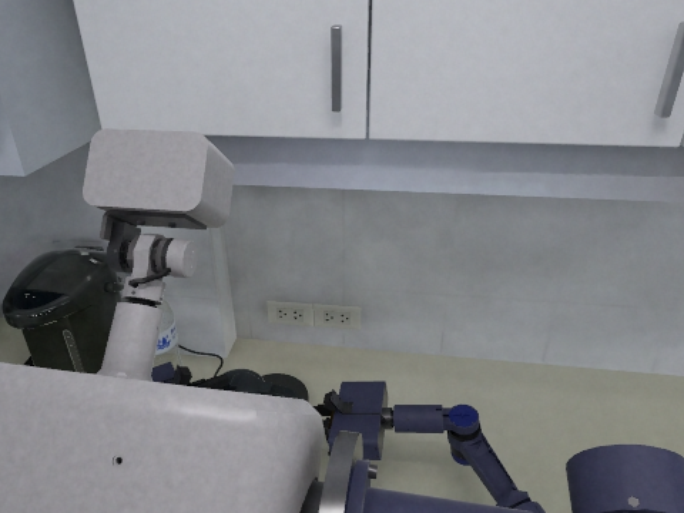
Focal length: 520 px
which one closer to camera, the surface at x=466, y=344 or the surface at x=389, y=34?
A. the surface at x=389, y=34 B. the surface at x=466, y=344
A
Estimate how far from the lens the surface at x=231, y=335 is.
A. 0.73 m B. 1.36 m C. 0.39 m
B
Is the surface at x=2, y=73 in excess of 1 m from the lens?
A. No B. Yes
A
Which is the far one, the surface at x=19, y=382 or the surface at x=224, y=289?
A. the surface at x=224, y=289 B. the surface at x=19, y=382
A
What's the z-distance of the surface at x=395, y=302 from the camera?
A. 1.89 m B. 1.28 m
B
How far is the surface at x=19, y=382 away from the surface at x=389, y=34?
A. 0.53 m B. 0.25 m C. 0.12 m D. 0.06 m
A
